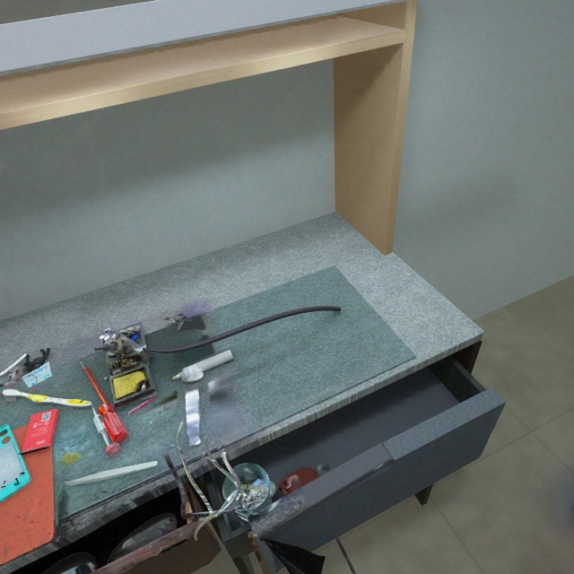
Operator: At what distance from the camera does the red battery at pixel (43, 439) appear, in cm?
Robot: 62.2
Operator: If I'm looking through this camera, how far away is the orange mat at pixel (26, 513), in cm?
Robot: 54.8
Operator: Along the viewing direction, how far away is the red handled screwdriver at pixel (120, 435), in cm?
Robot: 60.7
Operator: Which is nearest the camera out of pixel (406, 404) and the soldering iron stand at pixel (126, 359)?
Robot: soldering iron stand at pixel (126, 359)
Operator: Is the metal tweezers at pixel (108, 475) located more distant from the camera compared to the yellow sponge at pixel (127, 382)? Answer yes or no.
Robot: no
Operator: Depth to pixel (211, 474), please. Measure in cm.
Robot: 65.6
